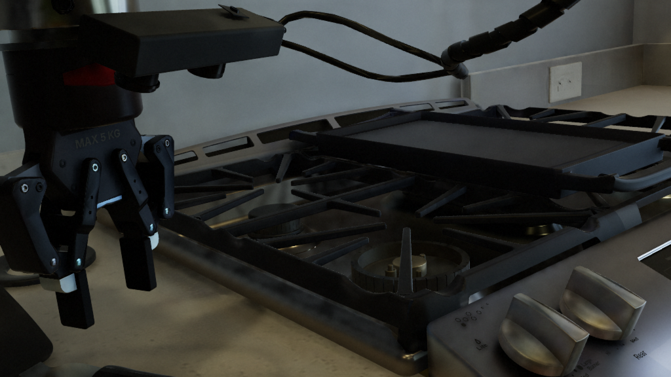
Question: I need to know which of the black griddle seen at column 511, row 163 and the spot at column 274, row 335 is farther from the camera.
1. the spot at column 274, row 335
2. the black griddle seen at column 511, row 163
Answer: 2

Question: Is the spot at column 580, row 129 farther from the camera than the range knob seen at column 614, row 305, or is it the other way around?
1. the spot at column 580, row 129
2. the range knob seen at column 614, row 305
Answer: 1

Question: Find the depth of the spot at column 651, row 282.
1. 0.560 metres
2. 0.258 metres
Answer: 1

Question: If I'm looking through this camera, how far away is the spot at column 291, row 177?
1. 1.004 metres
2. 1.611 metres
3. 0.390 metres
4. 0.625 metres
Answer: 1

